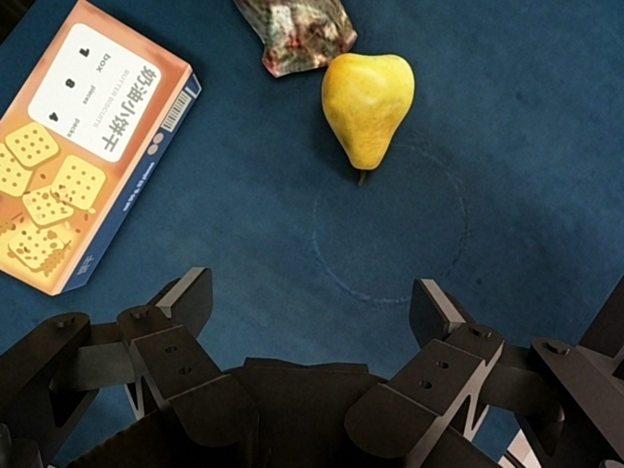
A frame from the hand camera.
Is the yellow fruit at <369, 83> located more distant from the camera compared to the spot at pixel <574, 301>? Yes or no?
no
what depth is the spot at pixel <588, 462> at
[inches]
3 in
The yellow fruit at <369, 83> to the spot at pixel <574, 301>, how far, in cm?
31 cm
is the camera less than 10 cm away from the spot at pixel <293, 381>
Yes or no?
yes
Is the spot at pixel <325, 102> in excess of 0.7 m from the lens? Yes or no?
no
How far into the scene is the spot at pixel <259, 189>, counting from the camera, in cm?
32 cm
